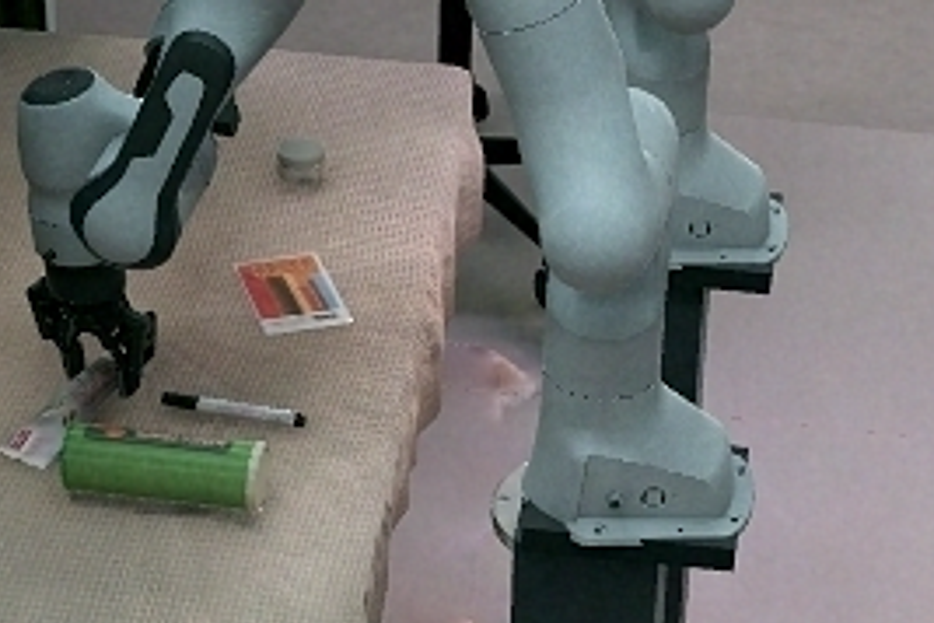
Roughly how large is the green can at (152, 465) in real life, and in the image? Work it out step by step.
Physical size ≈ 17.4 cm
Opposite edges: (63, 455), (247, 476)
Size in the image = √((247 - 63)² + (476 - 455)²) = 185 px
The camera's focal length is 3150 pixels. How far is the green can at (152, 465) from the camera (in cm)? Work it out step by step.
Depth = focal length × physical size / size in the image = 3150 × 17.4 / 185 = 296.3 cm
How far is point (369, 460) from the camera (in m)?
3.088
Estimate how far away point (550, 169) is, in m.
2.757
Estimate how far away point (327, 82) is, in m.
3.685
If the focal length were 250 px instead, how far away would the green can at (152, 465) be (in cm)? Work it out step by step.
Depth = focal length × physical size / size in the image = 250 × 17.4 / 185 = 23.5 cm
